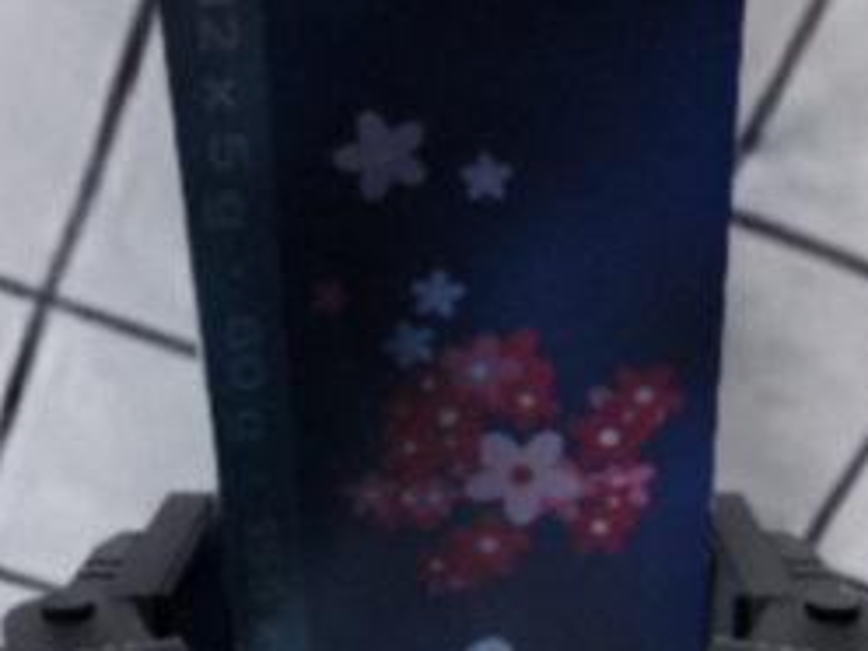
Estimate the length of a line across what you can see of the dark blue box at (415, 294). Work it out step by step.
Real size ~ 5.0 cm
Opposite edges: (192, 301), (727, 285)
Apparent size = sqrt((727 - 192)**2 + (301 - 285)**2) = 535 px
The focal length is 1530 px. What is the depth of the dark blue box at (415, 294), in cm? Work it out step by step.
Distance = focal length * real size / apparent size = 1530 * 5.0 / 535 = 14.3 cm
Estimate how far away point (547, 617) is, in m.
0.162
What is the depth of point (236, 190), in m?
0.140
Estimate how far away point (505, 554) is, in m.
0.159
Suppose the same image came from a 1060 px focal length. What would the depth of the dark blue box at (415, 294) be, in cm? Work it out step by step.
Distance = focal length * real size / apparent size = 1060 * 5.0 / 535 = 9.9 cm
